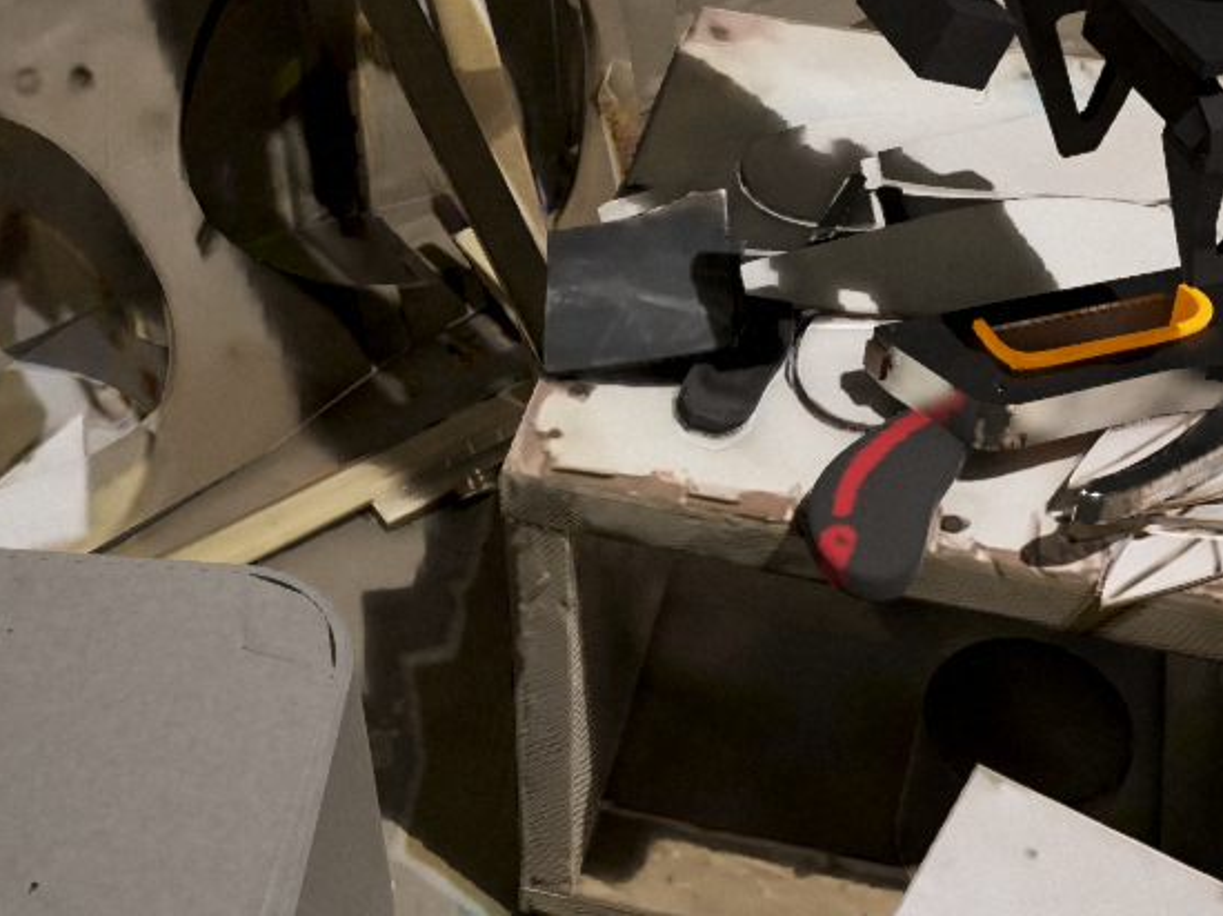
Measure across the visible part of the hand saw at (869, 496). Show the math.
True span: about 4.1 cm
Opposite edges: (820, 474), (931, 525)
Span in pixels = sqrt((931 - 820)^2 + (525 - 474)^2) = 122 px
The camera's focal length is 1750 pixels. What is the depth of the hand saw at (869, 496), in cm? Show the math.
Distance = focal length * true span / span in pixels = 1750 * 4.1 / 122 = 58.8 cm
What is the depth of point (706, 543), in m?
0.616
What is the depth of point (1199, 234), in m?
0.541
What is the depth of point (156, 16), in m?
0.901
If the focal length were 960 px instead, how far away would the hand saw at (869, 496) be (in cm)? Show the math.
Distance = focal length * true span / span in pixels = 960 * 4.1 / 122 = 32.3 cm
